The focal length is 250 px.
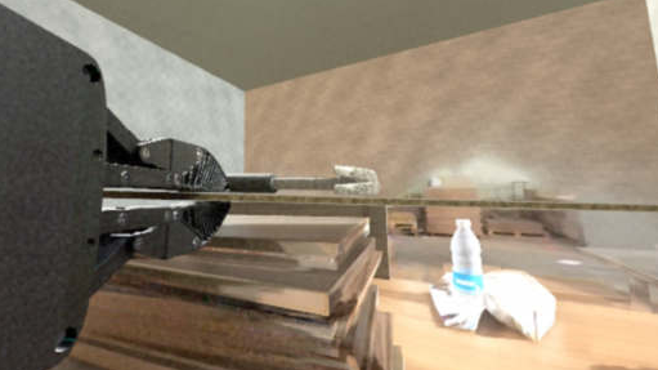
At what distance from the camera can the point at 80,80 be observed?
57 millimetres

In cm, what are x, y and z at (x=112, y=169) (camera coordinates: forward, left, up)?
(8.2, 7.9, 0.6)

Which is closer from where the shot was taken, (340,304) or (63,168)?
(63,168)

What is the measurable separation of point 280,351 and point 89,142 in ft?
0.89

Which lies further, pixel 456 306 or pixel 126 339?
pixel 456 306

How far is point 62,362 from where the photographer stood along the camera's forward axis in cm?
34.5

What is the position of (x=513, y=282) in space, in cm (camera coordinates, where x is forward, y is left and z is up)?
(71.1, -45.5, -24.2)

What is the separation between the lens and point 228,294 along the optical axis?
0.706ft

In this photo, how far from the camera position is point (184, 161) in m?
0.12

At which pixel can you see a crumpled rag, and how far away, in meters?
(520, 299), 0.611 meters

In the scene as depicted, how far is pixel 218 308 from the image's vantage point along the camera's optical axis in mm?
251

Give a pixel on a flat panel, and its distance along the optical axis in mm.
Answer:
[424, 201], 159 mm

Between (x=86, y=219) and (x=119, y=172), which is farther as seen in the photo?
(x=119, y=172)

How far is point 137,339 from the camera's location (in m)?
0.33

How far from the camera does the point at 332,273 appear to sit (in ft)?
0.75

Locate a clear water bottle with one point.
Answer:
[471,282]

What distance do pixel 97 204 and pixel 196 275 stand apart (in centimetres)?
19.2

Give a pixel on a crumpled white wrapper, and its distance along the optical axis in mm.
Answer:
(455,311), 613 mm

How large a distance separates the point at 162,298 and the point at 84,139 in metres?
0.29

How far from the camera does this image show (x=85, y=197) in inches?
2.39
